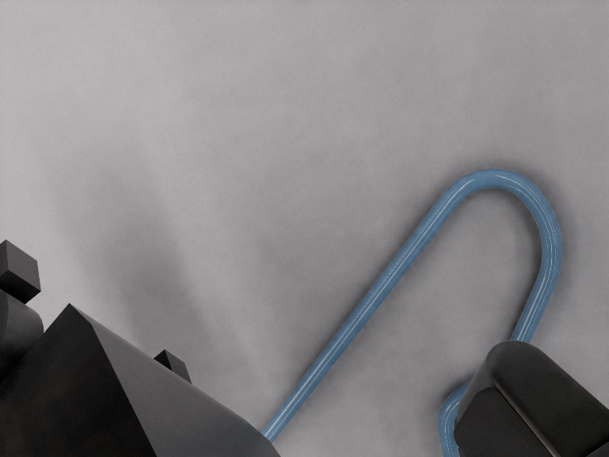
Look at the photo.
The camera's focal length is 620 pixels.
camera to the blue hanger at pixel 532,312 distance pls
Answer in a sentence.

Measured from the camera, the blue hanger at pixel 532,312 is 15.2 cm away.

Quick one: depth of point 189,198? Answer in a sentence.

Point 189,198 lies at roughly 16.1 cm from the camera.

I want to know how far the blue hanger at pixel 532,312 is from point 373,451. Answer in a sentence.

Point 373,451 lies at a distance from the blue hanger at pixel 532,312 of about 6.5 cm.

Compute the depth of point 375,73 in camera coordinates. Answer in a sentence.

The distance from the camera to point 375,73 is 14.2 cm.

